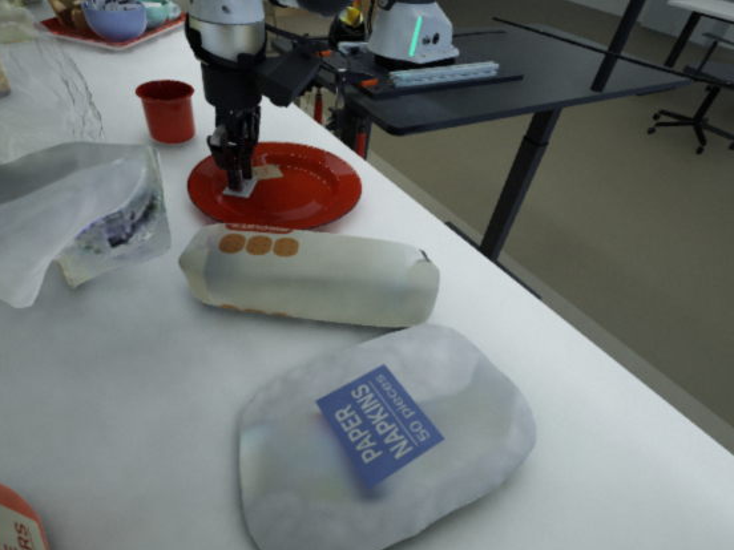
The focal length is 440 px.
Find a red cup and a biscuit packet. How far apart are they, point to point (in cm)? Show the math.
Red cup: pixel (162, 108), depth ≈ 71.3 cm
Biscuit packet: pixel (305, 278), depth ≈ 45.1 cm
Gap in the image plane ≈ 38.4 cm
Depth gap = 71.3 - 45.1 = 26.2 cm
Total distance = sqrt(gap in the image plane^2 + depth gap^2) = sqrt(38.4^2 + 26.2^2) = 46.5 cm
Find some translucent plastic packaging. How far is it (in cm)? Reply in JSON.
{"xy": [12, 227], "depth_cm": 33.1}
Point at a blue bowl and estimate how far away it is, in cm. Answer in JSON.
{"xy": [111, 25], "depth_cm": 104.5}
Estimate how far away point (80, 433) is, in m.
0.383
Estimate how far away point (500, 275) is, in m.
0.592
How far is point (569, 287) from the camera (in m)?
2.008
